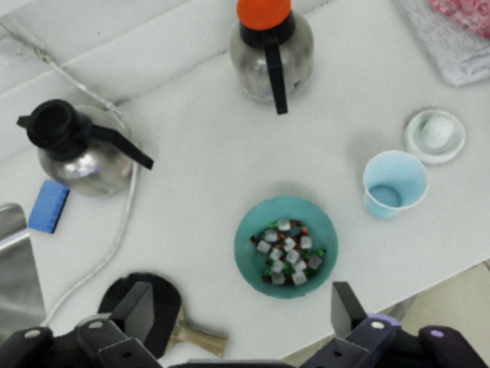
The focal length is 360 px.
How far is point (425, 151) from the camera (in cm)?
65.6
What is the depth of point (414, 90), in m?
0.706
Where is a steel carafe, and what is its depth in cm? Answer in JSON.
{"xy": [91, 148], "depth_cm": 63.4}
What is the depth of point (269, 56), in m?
0.580
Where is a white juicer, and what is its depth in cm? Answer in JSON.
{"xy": [426, 139], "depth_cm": 64.4}
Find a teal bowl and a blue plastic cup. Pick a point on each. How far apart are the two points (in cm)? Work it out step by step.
Teal bowl: at (320, 228), depth ≈ 63.0 cm
Blue plastic cup: at (395, 186), depth ≈ 64.2 cm
Offset across the image ≈ 15.3 cm
Depth offset = 64.2 - 63.0 = 1.2 cm
Total distance = √(offset across the image² + depth offset²) = √(15.3² + 1.2²) = 15.3 cm
